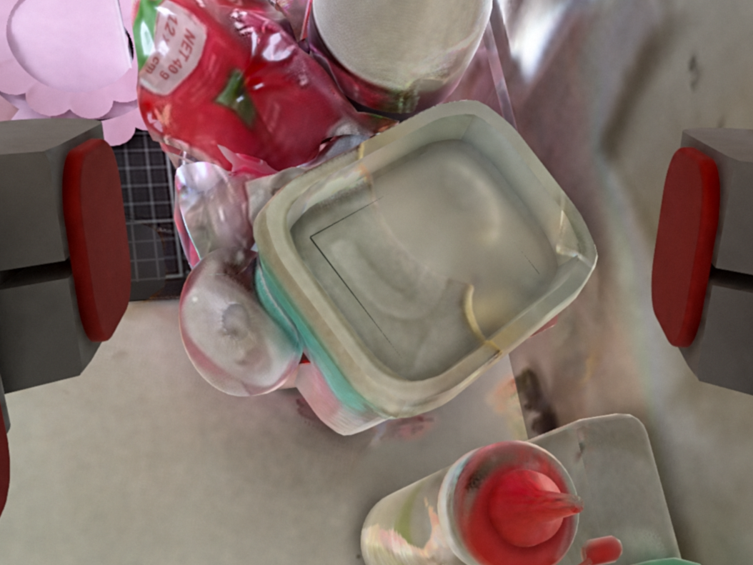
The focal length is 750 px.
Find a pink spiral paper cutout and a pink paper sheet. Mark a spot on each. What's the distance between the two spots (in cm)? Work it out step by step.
Pink spiral paper cutout: pixel (90, 106), depth ≈ 38.5 cm
Pink paper sheet: pixel (57, 44), depth ≈ 39.2 cm
Difference in the image plane ≈ 4.0 cm
Depth difference = 39.2 − 38.5 = 0.7 cm
Total distance = √(difference in the image plane² + depth difference²) = √(4.0² + 0.7²) = 4.1 cm
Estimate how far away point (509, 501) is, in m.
0.221
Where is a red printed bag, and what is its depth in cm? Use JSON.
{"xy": [286, 105], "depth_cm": 29.5}
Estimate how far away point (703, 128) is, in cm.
14.1
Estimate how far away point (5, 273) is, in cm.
10.8
